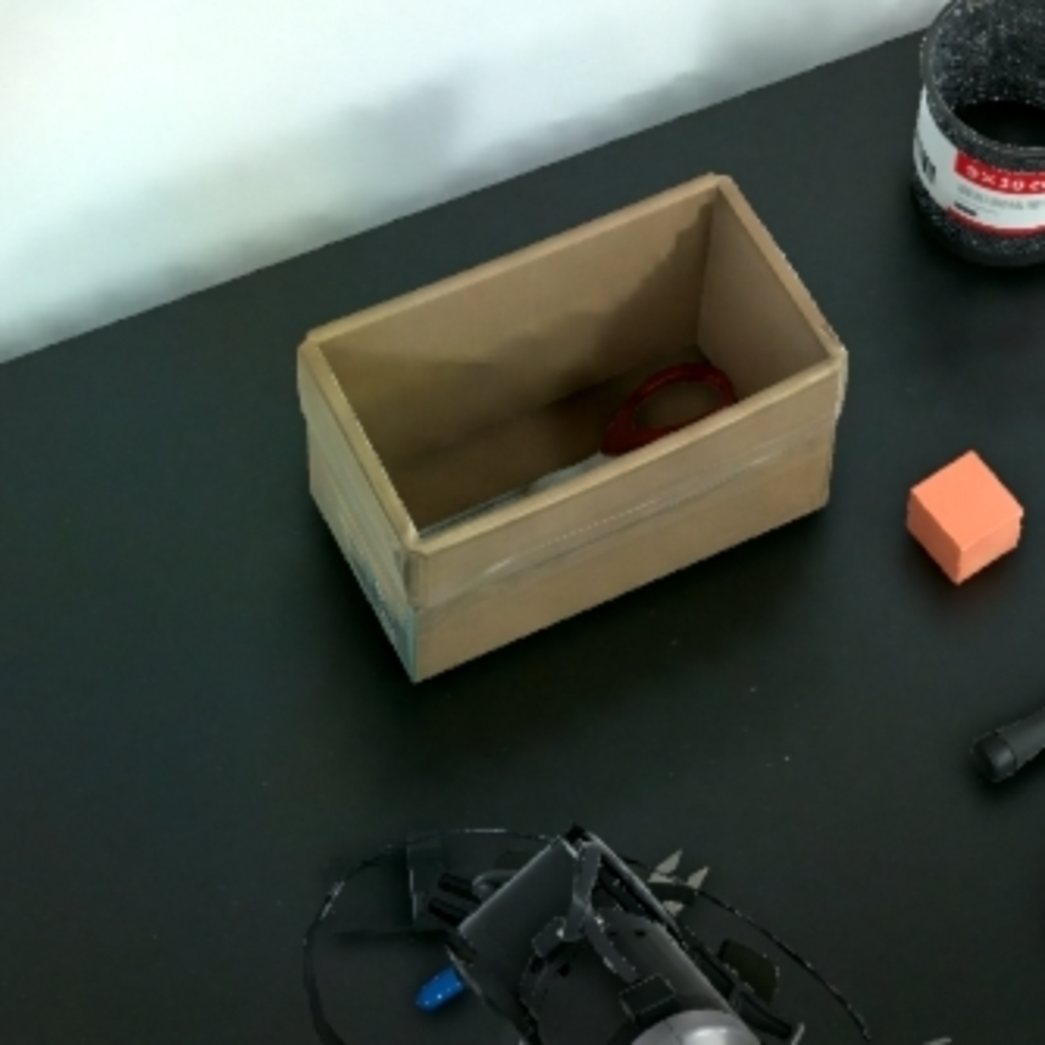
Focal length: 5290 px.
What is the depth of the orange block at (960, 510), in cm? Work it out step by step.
Real span ≈ 4.5 cm
Edge pixels: (935, 473), (993, 559)
Span in the image = √((993 − 935)² + (559 − 473)²) = 104 px
Distance = focal length × real span / span in the image = 5290 × 4.5 / 104 = 228.9 cm
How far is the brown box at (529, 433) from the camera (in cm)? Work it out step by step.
Real span ≈ 22.5 cm
Edge pixels: (326, 522), (819, 309)
Span in the image = √((819 − 326)² + (522 − 309)²) = 537 px
Distance = focal length × real span / span in the image = 5290 × 22.5 / 537 = 221.6 cm
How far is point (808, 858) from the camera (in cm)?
216.2
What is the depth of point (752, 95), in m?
2.335
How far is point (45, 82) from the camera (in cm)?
215.5
